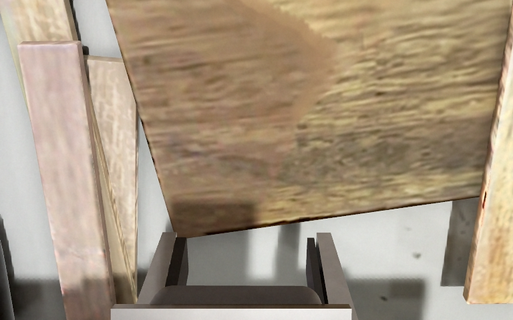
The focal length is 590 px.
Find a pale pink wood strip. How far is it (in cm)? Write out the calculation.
Position in the image: (81, 199)
Opposite edges: (42, 184), (99, 176)
Apparent span = sqrt((99 - 42)^2 + (184 - 176)^2) = 58 px
Real span ≈ 2.0 cm
Depth = focal length * real span / apparent span = 590 * 2.0 / 58 = 20.3 cm
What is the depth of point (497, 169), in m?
0.20
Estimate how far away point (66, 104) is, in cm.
19.7
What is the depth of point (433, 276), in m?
0.25
